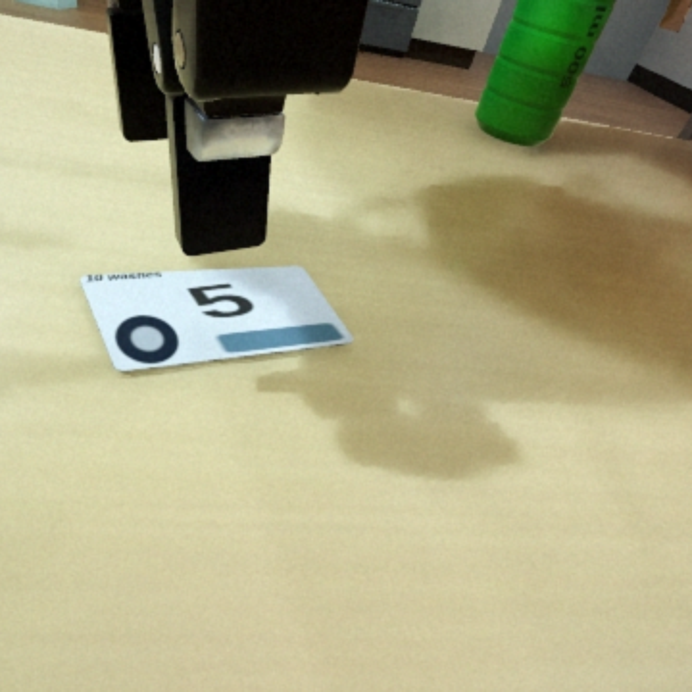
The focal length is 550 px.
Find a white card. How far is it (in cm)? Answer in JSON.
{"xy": [141, 316], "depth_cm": 18.2}
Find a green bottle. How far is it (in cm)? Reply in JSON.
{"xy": [548, 81], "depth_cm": 38.7}
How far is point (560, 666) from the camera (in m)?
0.12
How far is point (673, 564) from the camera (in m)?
0.15
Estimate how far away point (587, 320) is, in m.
0.24
